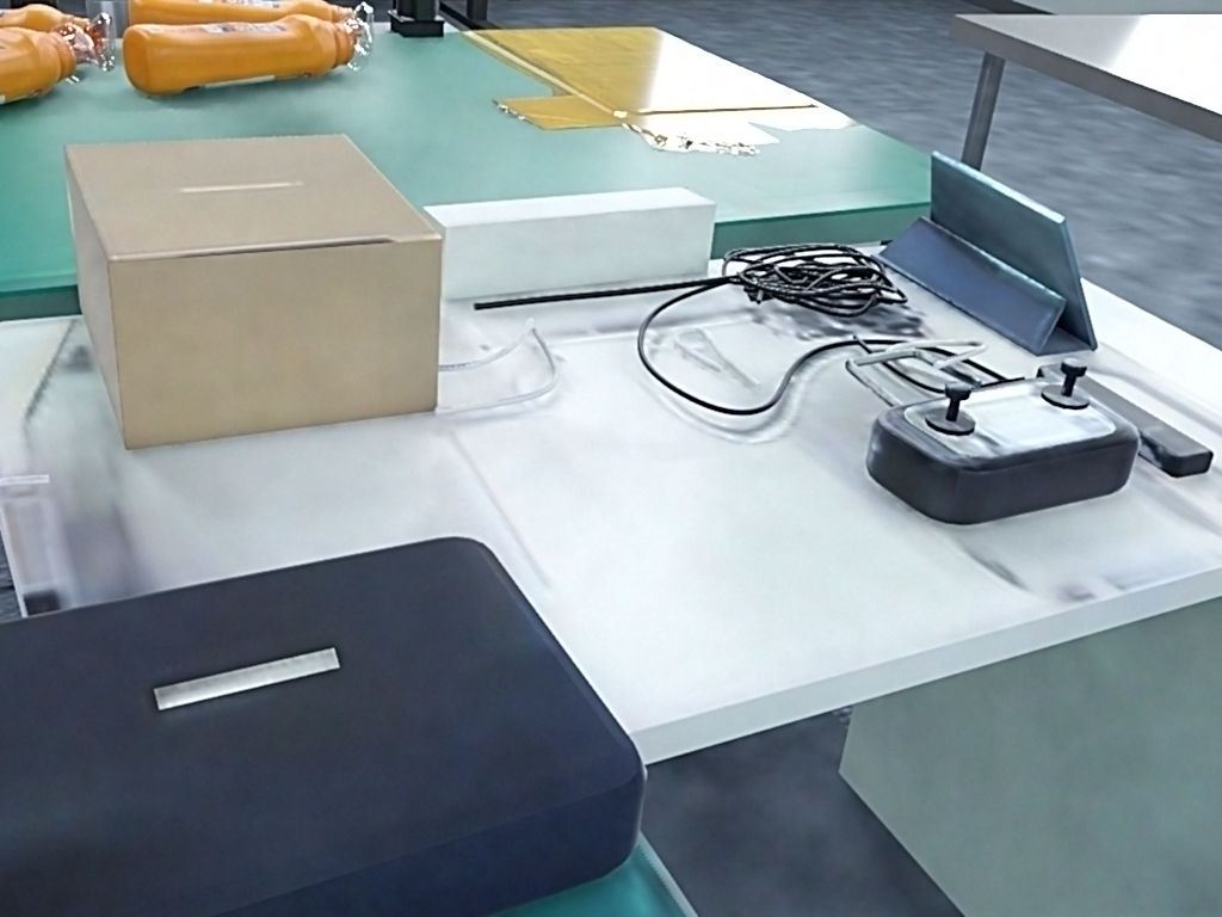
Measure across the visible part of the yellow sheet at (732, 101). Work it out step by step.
Actual size ~ 47.8 cm
Opposite edges: (503, 62), (859, 123)
Size in the image = sqrt((859 - 503)**2 + (123 - 62)**2) = 361 px
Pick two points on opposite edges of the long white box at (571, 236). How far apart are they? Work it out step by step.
Actual size ~ 8.0 cm
Opposite edges: (568, 196), (575, 285)
Size in the image = sqrt((575 - 568)**2 + (285 - 196)**2) = 89 px
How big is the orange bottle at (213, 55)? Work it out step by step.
Actual size ~ 27.1 cm
Opposite edges: (122, 61), (350, 47)
Size in the image = sqrt((350 - 122)**2 + (61 - 47)**2) = 228 px
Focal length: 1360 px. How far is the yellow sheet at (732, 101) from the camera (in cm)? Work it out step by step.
Depth = focal length * actual size / size in the image = 1360 * 47.8 / 361 = 180.1 cm
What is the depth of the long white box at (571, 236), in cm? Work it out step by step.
Depth = focal length * actual size / size in the image = 1360 * 8.0 / 89 = 122.2 cm
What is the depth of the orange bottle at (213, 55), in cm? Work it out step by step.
Depth = focal length * actual size / size in the image = 1360 * 27.1 / 228 = 161.6 cm
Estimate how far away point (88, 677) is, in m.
0.590
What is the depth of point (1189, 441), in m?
0.987
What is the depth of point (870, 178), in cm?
149.8
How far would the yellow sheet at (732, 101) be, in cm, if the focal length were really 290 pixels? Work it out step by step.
Depth = focal length * actual size / size in the image = 290 * 47.8 / 361 = 38.4 cm
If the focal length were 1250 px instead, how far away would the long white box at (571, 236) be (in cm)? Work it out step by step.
Depth = focal length * actual size / size in the image = 1250 * 8.0 / 89 = 112.4 cm
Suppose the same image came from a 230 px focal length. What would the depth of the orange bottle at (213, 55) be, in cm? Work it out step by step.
Depth = focal length * actual size / size in the image = 230 * 27.1 / 228 = 27.3 cm
